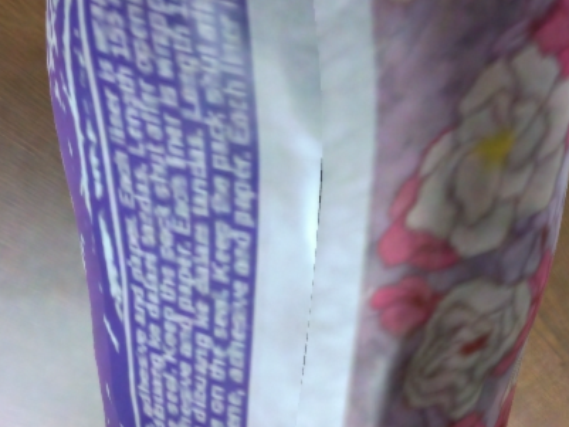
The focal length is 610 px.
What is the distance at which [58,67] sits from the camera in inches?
1.95

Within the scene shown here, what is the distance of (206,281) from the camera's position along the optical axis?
46 mm

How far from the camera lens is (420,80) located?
3.9 cm

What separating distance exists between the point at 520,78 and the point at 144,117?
1.00 inches

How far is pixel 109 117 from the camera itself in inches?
1.83

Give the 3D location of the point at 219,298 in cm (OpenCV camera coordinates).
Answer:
(-0.5, 0.6, 4.6)

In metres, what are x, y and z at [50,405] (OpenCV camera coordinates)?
(-0.125, 0.103, 0.323)

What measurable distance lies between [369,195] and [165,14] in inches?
0.71

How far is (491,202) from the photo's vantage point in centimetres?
3.8

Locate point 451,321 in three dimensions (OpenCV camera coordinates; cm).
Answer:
(1.1, 0.7, 3.9)

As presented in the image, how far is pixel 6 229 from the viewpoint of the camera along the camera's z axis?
264 millimetres

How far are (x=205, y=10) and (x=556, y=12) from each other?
21 millimetres

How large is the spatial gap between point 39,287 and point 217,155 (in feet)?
0.876

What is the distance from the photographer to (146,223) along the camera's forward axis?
0.048 metres

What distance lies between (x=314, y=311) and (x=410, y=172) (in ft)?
0.038

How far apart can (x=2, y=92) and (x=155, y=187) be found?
217mm

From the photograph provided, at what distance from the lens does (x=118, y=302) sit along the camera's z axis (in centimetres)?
5.2

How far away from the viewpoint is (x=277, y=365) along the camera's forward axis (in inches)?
1.72
